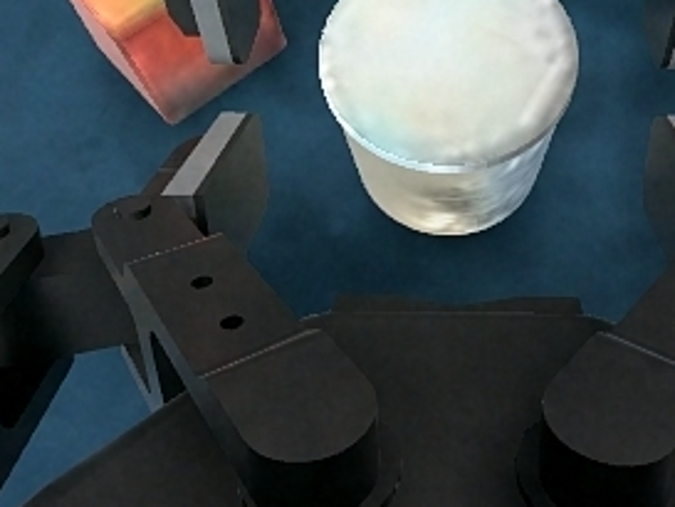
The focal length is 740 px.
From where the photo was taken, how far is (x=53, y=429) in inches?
7.33

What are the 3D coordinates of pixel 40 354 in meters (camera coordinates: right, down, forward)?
(-0.042, 0.014, 0.118)

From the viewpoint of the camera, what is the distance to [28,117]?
8.55 inches

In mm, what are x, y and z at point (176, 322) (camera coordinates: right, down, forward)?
(-17, 7, 84)

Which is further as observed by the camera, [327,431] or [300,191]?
[300,191]

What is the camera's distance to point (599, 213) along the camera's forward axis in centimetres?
18.4

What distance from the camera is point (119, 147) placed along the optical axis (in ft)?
0.689

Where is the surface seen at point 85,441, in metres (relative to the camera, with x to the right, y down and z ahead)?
(-0.056, 0.042, 0.184)

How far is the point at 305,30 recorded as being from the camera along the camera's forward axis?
0.216m

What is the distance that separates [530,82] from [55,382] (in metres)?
0.100

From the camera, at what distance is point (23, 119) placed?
8.55 inches

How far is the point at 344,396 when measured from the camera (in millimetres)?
68

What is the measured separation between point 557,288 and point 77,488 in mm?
131

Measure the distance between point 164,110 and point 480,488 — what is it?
15.6 cm

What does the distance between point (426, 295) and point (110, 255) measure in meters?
0.095

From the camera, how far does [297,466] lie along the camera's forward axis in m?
0.063

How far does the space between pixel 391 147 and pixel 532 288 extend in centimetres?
5.9

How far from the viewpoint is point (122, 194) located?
205 millimetres

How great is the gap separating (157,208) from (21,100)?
0.414 feet
